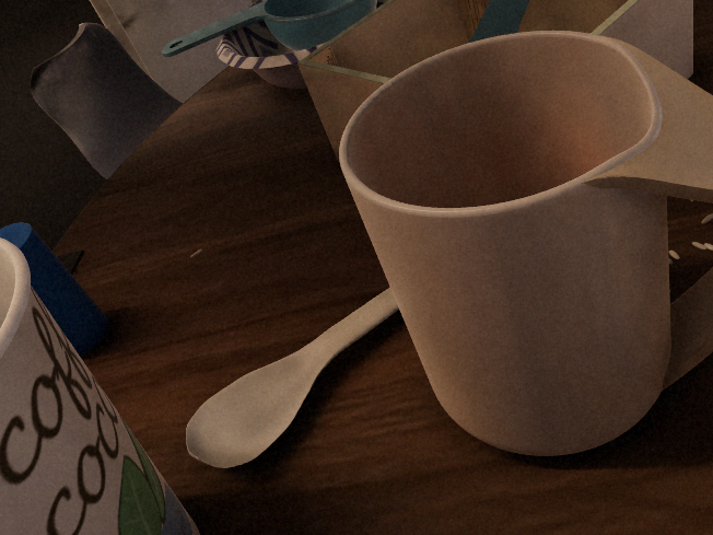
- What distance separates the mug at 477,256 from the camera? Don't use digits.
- One hundred forty-four millimetres
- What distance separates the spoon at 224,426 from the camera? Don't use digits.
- Two hundred forty-eight millimetres
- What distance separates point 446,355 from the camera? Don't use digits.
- One hundred seventy-nine millimetres
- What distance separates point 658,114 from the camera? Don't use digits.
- One hundred forty-eight millimetres
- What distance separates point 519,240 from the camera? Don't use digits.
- One hundred thirty-nine millimetres
